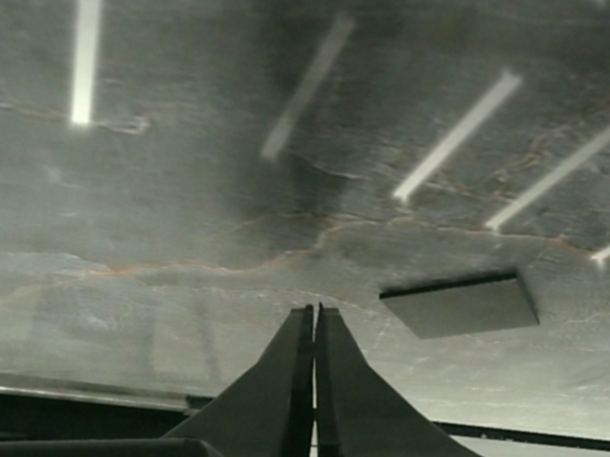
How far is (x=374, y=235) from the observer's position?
0.460 feet

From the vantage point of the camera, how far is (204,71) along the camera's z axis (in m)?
0.095

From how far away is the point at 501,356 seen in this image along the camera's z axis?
8.56 inches

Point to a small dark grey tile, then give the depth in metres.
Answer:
(496, 300), 0.165 metres

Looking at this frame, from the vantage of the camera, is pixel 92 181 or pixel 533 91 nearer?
pixel 533 91

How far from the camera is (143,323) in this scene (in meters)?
0.197

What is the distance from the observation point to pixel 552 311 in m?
0.178

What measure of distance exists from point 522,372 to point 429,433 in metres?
0.172

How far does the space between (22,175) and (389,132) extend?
7.2 cm

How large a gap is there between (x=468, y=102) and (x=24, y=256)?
4.49 inches

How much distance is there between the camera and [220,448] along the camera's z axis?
0.235ft

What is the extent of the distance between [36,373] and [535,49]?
23.2cm

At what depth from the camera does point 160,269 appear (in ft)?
0.527

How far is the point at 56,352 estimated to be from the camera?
228 mm

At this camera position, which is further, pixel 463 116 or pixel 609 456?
pixel 609 456

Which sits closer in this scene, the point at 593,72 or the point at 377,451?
the point at 377,451

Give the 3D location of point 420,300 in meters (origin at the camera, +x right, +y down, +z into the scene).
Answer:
(0.031, 0.019, 0.167)

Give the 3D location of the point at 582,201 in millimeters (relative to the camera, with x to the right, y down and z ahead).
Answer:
(56, -5, 124)
